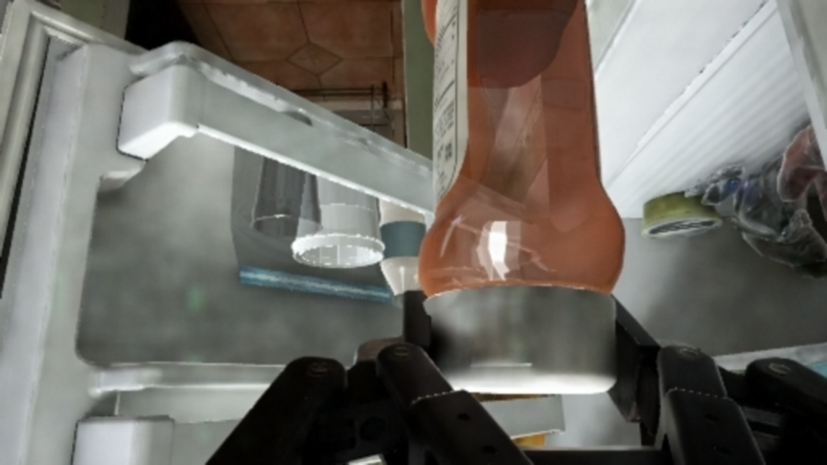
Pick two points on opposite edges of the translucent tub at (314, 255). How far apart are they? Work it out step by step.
Physical size ≈ 7.8 cm
Edge pixels: (300, 255), (376, 255)
Size in the image = 376 - 300 = 76 px
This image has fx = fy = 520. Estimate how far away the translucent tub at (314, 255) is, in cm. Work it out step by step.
Distance from the camera = focal length · physical size / size in the image = 520 · 7.8 / 76 = 53.4 cm
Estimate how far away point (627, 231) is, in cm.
91.8
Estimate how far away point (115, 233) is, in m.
0.434
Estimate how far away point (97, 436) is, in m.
0.319
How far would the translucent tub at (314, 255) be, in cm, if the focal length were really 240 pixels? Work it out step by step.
Distance from the camera = focal length · physical size / size in the image = 240 · 7.8 / 76 = 24.6 cm
